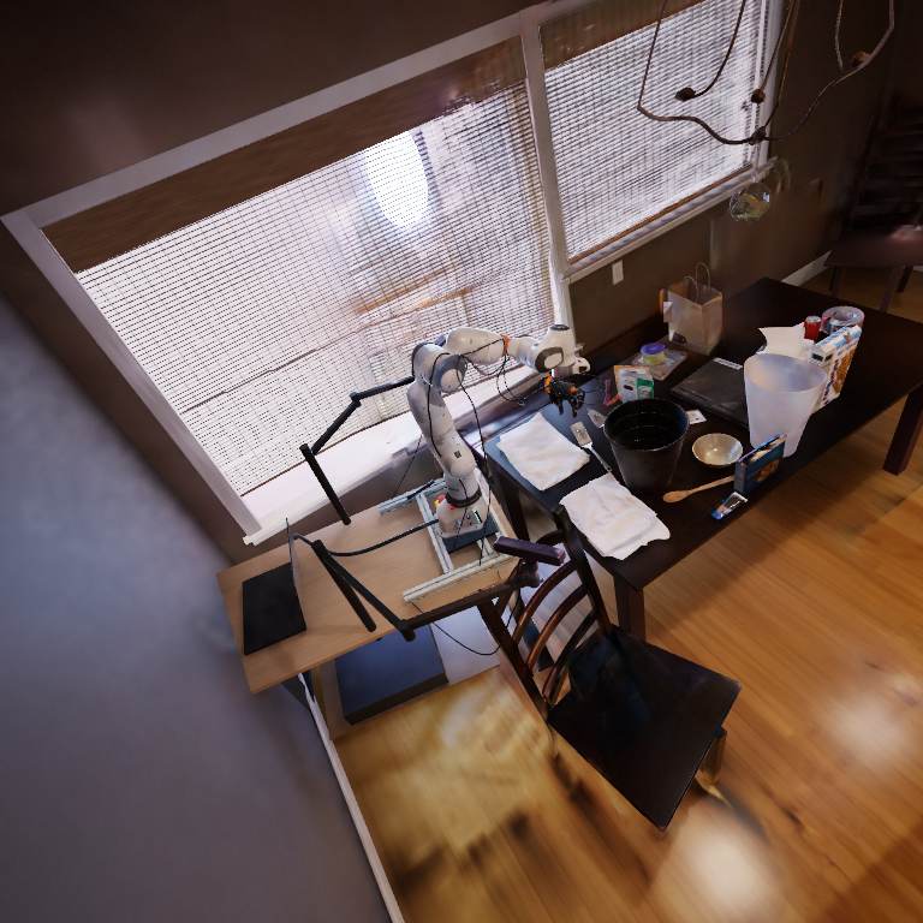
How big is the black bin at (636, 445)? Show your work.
Physical size ≈ 32.9 cm
Edges: (626, 484), (655, 397)
Apparent size = sqrt((655 - 626)^2 + (484 - 397)^2) = 92 px
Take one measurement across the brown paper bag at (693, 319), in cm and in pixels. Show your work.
Physical size ≈ 33.5 cm
Edges: (690, 276), (696, 351)
Apparent size = sqrt((696 - 690)^2 + (351 - 276)^2) = 75 px
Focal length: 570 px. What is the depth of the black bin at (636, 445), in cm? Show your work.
Distance from the camera = focal length * physical size / apparent size = 570 * 32.9 / 92 = 203.8 cm
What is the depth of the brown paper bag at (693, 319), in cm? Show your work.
Distance from the camera = focal length * physical size / apparent size = 570 * 33.5 / 75 = 254.6 cm
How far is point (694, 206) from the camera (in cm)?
310.4
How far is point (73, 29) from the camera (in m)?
1.619
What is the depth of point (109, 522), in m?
1.559
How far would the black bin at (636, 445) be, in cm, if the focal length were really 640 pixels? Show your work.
Distance from the camera = focal length * physical size / apparent size = 640 * 32.9 / 92 = 228.9 cm
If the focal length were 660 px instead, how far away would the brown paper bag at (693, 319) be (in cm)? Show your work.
Distance from the camera = focal length * physical size / apparent size = 660 * 33.5 / 75 = 294.8 cm
